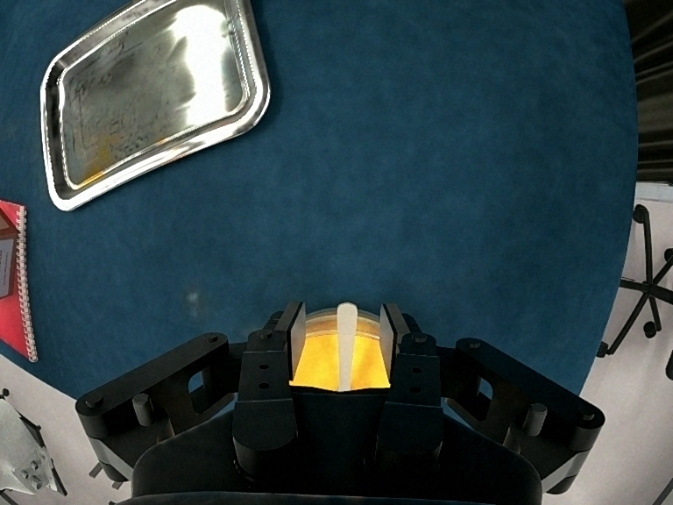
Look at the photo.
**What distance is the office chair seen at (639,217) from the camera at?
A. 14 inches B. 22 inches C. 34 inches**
C. 34 inches

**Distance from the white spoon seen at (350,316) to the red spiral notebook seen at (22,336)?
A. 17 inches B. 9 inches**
A. 17 inches

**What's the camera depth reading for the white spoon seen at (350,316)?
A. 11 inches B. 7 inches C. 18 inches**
B. 7 inches

